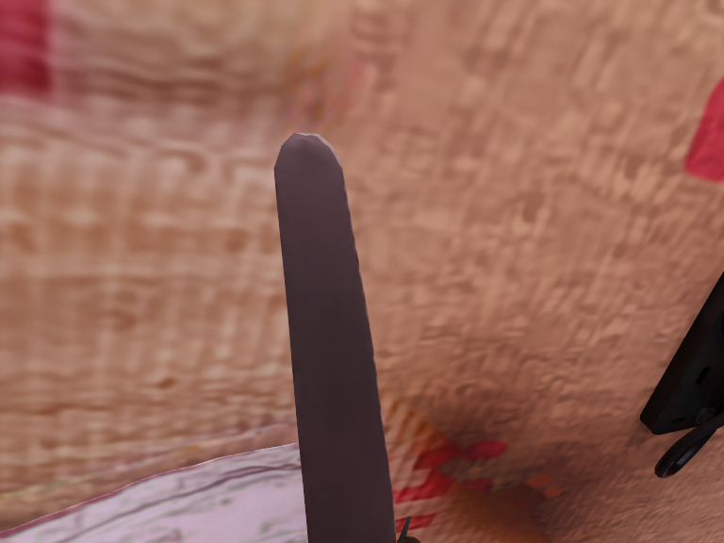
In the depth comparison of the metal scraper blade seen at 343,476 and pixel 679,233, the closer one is the metal scraper blade seen at 343,476.
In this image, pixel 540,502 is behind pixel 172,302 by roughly 0.15 m.
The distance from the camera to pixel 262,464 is 0.21 m.
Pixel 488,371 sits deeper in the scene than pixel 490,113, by 0.07 m.
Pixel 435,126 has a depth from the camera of 0.15 m.
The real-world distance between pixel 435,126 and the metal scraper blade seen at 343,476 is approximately 0.11 m.
